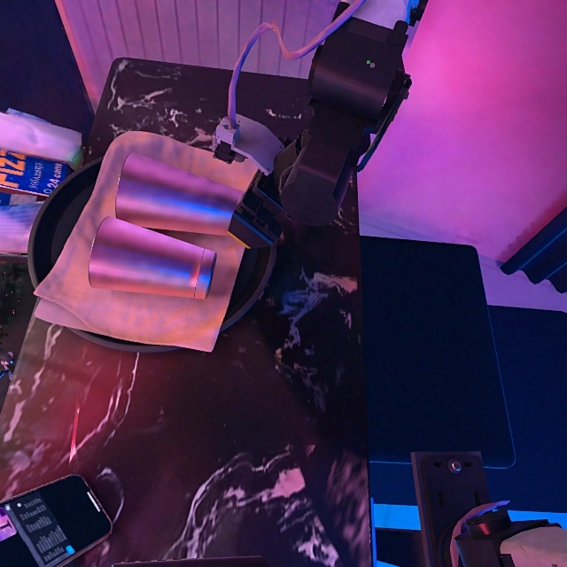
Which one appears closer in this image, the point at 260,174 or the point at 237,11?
the point at 260,174

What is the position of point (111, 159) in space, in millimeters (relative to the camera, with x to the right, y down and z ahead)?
(-243, -174, 644)

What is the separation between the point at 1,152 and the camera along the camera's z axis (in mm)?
703

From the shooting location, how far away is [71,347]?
1.798 ft

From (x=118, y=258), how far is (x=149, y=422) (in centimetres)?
18.9

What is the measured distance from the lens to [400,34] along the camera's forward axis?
0.387m

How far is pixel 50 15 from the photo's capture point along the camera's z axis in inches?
60.62

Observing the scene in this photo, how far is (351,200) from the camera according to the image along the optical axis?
0.694m

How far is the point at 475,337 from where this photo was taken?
3.190ft

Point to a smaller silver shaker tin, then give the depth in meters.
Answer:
[143, 261], 0.522 meters

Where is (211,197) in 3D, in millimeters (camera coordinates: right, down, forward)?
(-91, -108, 574)

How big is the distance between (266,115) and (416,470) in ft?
1.880

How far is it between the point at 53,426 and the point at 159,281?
0.645 feet

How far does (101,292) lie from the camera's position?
0.575 m

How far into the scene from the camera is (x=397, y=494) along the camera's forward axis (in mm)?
1492

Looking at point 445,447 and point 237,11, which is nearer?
point 445,447

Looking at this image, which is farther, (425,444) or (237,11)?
(237,11)

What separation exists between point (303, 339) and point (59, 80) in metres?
1.622
